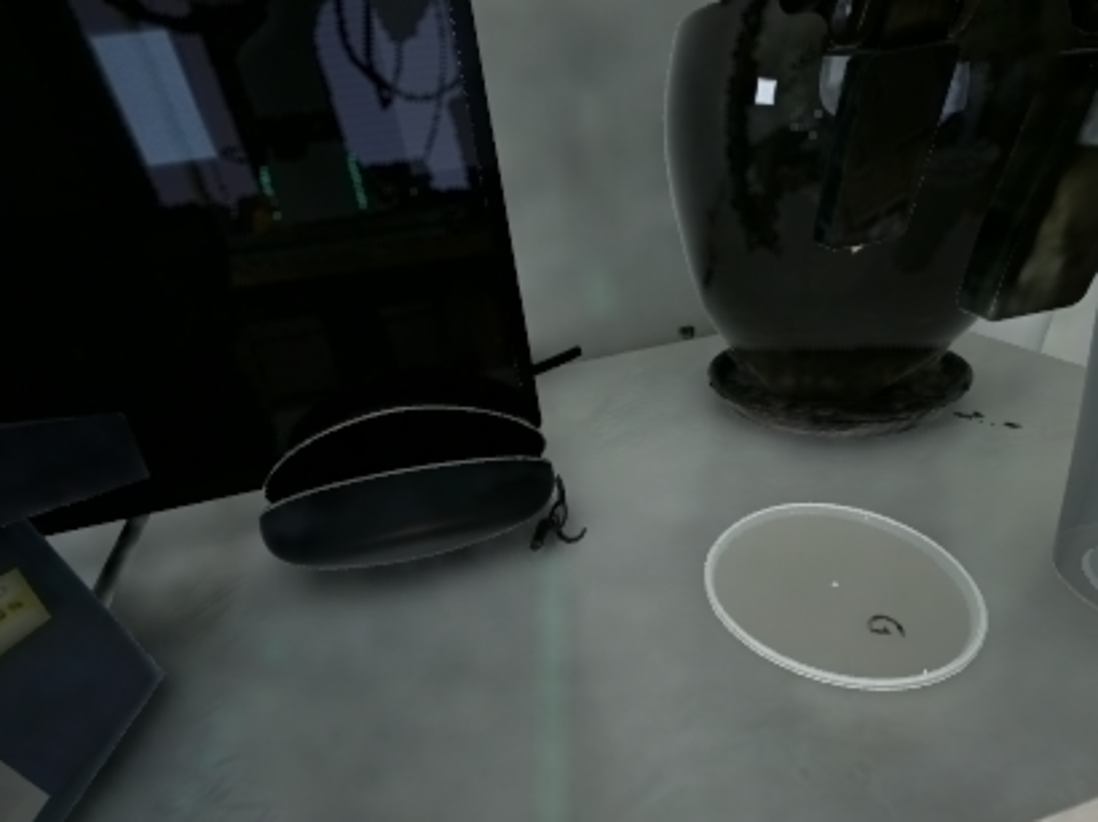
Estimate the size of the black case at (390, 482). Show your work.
Actual span ≈ 15.5 cm
Opposite edges: (265, 494), (551, 467)
Span in pixels = √((551 - 265)² + (494 - 467)²) = 287 px
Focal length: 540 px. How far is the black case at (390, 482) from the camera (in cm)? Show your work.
Distance = focal length · actual span / span in pixels = 540 · 15.5 / 287 = 29.2 cm
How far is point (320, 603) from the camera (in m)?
0.276
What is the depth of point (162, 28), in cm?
22.0
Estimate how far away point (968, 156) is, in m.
0.241
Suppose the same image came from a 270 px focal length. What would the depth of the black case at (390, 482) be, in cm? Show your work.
Distance = focal length · actual span / span in pixels = 270 · 15.5 / 287 = 14.6 cm
